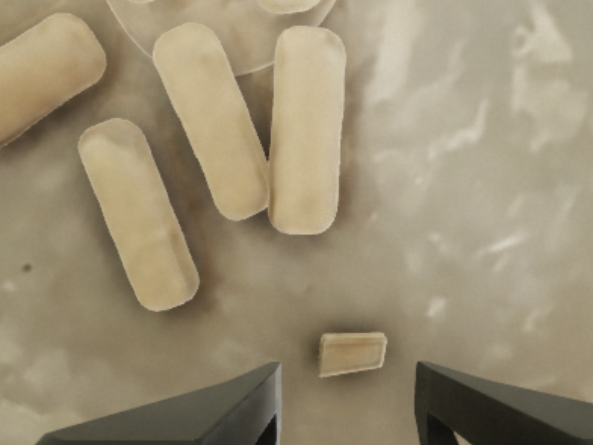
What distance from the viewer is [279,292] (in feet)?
0.523

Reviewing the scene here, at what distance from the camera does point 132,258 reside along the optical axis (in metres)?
0.145

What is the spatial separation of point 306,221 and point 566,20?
101 mm

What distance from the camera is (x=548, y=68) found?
0.155 metres

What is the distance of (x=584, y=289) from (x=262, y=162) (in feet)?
0.348

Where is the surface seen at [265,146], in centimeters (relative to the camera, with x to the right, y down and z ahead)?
(-0.9, -2.3, 15.9)

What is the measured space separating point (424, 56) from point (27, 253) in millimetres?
137

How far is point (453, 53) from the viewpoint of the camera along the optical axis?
0.156 m

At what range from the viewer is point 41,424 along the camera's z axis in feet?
0.536

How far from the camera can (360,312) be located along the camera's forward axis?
0.158m

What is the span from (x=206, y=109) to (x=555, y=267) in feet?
0.376

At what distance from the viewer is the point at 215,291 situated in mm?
160

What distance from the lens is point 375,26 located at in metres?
0.157

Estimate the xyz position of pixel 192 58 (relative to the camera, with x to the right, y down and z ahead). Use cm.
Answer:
(-2.8, -4.5, 14.3)
